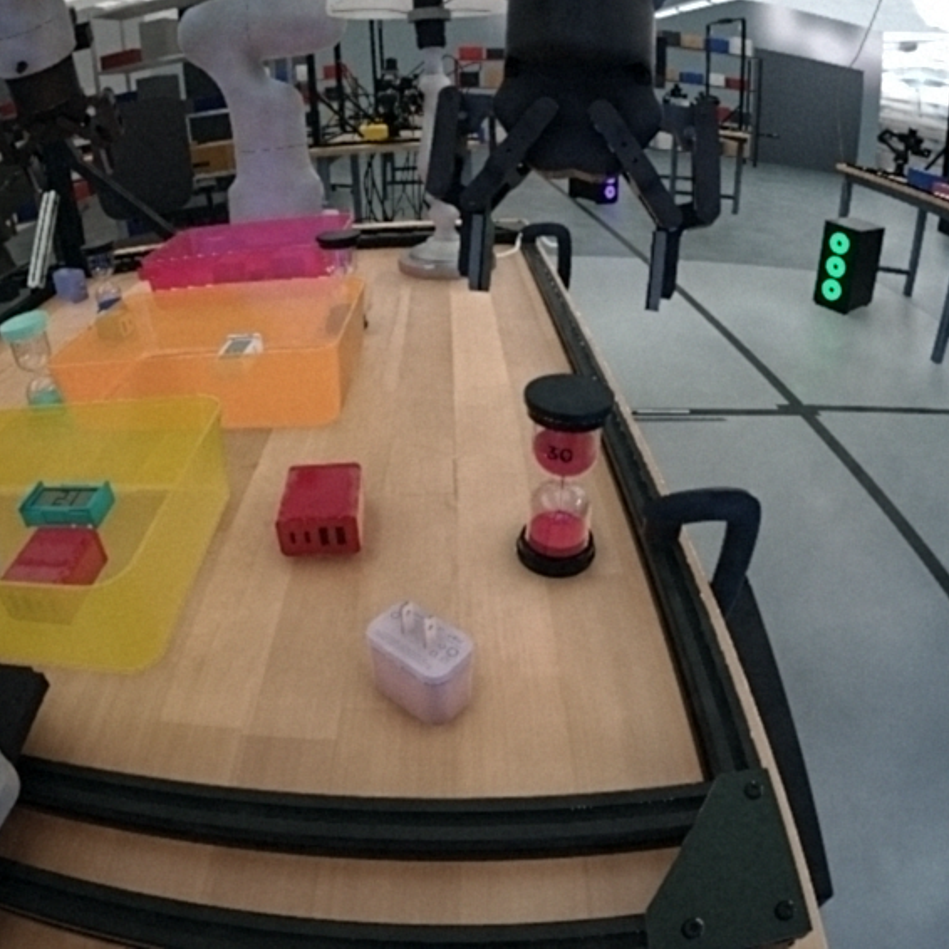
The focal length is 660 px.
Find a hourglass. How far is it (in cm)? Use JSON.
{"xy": [572, 398], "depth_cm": 30.6}
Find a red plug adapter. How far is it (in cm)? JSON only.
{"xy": [331, 517], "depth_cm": 35.9}
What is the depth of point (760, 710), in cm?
58.2
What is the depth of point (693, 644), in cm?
27.4
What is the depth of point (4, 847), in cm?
21.8
